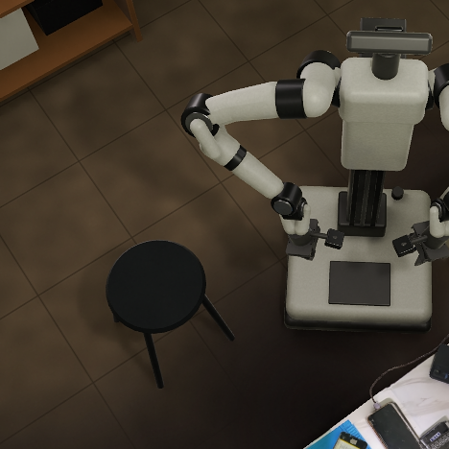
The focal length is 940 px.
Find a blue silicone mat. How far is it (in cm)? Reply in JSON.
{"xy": [325, 444], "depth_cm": 233.9}
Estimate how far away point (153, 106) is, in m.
3.559
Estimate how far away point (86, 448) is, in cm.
303.5
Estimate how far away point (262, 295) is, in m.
3.248
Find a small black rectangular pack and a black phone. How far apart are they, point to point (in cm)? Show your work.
Small black rectangular pack: pixel (424, 439), depth ≈ 232.8 cm
Black phone: pixel (385, 430), depth ≈ 234.4 cm
Offset in the image plane ≈ 9.8 cm
Depth offset = 234.4 - 232.8 = 1.6 cm
Total distance = √(offset in the image plane² + depth offset²) = √(9.8² + 1.6²) = 9.9 cm
